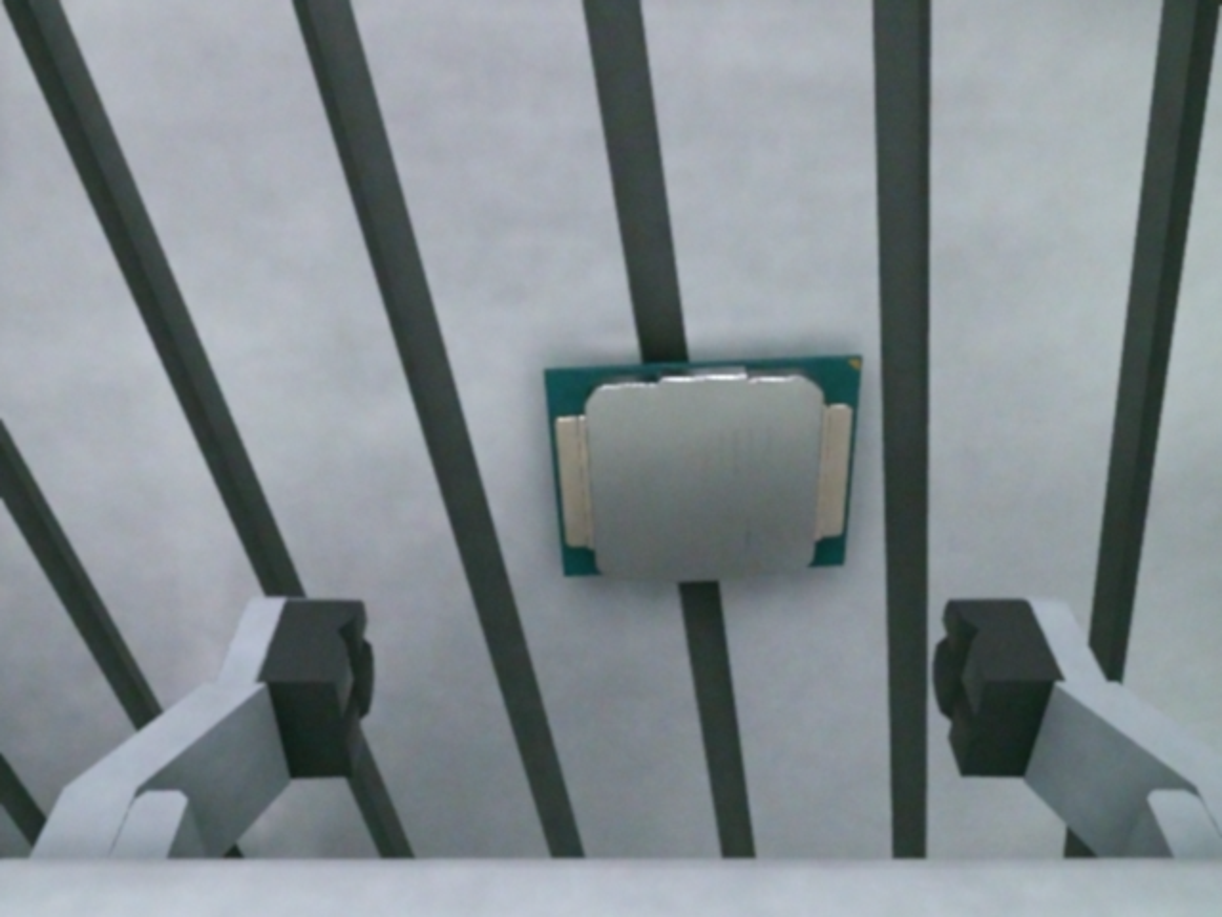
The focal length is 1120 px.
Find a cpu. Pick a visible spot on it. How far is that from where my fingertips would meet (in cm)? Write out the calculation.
Where the fingertips would meet: pixel (654, 626), depth ~ 15.5 cm
Cpu: pixel (711, 488), depth ~ 19.7 cm
Forward = object depth - fingertip depth = 19.7 - 15.5 = 4.2 cm
Right of the fingertips ~ 1.2 cm
Down from the fingertips ~ -1.8 cm
Distance = sqrt(forward**2 + right**2 + down**2) = sqrt(4.2**2 + 1.2**2 + (-1.8)**2) = 4.7 cm
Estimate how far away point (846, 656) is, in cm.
22.9
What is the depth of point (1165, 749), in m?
0.124
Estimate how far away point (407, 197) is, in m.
0.173
